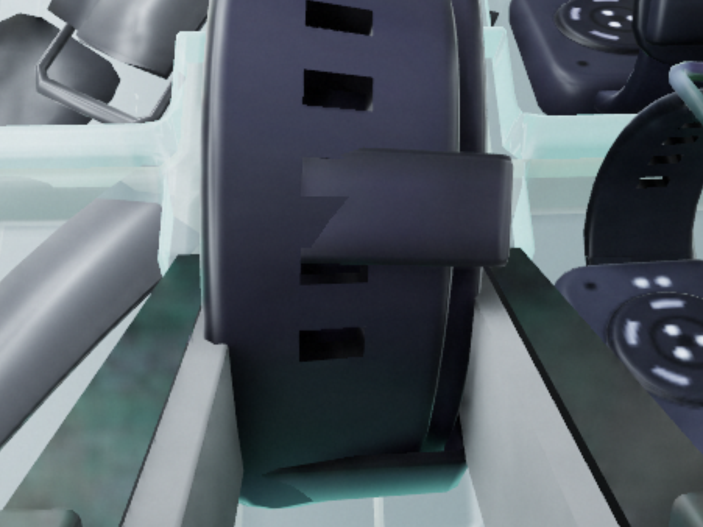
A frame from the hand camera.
[INFO] the buckled watch at <406, 225> distance from pixel <19, 410>: 9.0 cm.
[INFO] measured depth of pixel <418, 443>: 6.8 cm.
[INFO] pixel <416, 399> distance to camera: 6.4 cm.
[INFO] distant one of pixel <208, 44>, pixel <660, 155>: Pixel <660, 155>.
